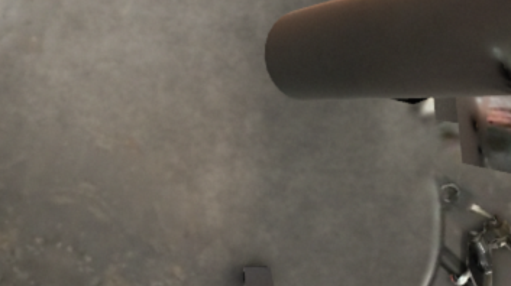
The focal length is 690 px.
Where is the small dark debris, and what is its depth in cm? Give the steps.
Pixel: (475, 244)
Endpoints: (455, 284), (510, 227)
Apparent size = √((510 - 455)² + (284 - 227)²) = 79 px
True size ≈ 13.0 cm
Distance = focal length · true size / apparent size = 690 · 13.0 / 79 = 113.5 cm
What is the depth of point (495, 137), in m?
0.310
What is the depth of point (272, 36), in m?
0.373
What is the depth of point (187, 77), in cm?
114.0
